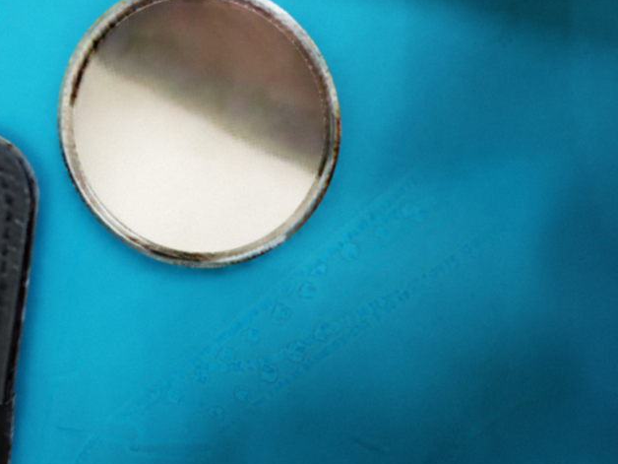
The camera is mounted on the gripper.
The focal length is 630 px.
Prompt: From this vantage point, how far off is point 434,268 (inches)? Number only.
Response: 4.3

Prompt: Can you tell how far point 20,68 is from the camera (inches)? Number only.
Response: 4.1

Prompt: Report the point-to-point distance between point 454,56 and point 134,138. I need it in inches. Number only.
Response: 2.2

